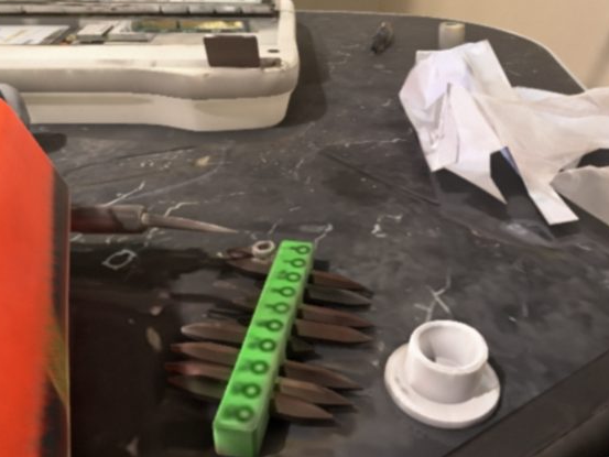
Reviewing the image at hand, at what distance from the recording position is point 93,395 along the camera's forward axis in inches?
5.97

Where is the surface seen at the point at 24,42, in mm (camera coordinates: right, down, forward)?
(-170, -111, 359)

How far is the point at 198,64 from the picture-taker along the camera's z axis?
0.301 meters

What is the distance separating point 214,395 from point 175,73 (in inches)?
7.20

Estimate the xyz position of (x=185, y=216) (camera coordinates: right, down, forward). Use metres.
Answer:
(-0.048, -0.004, 0.232)

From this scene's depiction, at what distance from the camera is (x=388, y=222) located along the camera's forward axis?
0.757 ft

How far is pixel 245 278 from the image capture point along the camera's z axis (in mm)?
198

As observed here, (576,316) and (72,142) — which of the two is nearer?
(576,316)

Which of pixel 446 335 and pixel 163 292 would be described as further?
pixel 163 292

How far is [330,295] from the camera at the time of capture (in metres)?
0.182

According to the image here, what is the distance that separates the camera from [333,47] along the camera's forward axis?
0.427 metres

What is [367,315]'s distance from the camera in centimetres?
18.3

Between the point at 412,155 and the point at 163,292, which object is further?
the point at 412,155

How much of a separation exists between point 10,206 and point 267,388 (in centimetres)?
7.3

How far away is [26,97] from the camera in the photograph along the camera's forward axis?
0.961 ft

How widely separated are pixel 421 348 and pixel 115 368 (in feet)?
0.288

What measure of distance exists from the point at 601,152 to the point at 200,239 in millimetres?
201
